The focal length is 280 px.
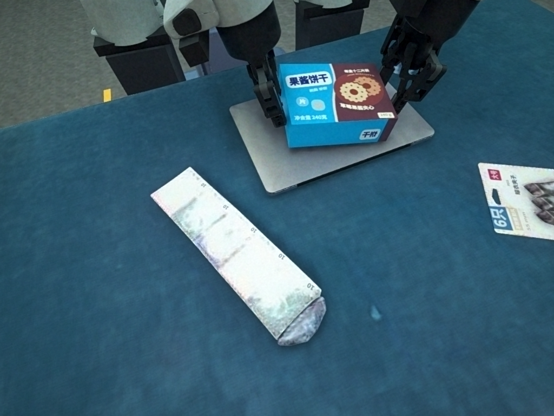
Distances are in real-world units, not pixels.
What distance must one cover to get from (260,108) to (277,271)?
0.31 metres

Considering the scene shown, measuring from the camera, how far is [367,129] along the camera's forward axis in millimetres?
435

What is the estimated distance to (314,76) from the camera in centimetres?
46.1

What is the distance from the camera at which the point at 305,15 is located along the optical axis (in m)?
0.70

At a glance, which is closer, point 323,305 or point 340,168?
point 323,305

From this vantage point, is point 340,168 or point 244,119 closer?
point 340,168

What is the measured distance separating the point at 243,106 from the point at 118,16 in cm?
36.7

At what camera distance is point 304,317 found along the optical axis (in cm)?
33.3

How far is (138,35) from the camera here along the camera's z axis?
0.65 m

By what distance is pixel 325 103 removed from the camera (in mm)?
431

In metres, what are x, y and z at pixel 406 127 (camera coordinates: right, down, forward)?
(0.221, -0.137, 0.483)

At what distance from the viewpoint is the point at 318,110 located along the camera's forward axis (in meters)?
0.42

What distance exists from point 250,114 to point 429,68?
0.950 ft

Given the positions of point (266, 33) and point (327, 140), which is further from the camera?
point (327, 140)

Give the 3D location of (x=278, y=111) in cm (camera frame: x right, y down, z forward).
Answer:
(0.3, -13.4, 39.5)

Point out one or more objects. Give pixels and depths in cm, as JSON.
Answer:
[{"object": "long white box", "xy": [292, 312], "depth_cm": 33.4}]

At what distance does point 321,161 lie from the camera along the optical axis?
45.7cm

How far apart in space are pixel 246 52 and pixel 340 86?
0.18m
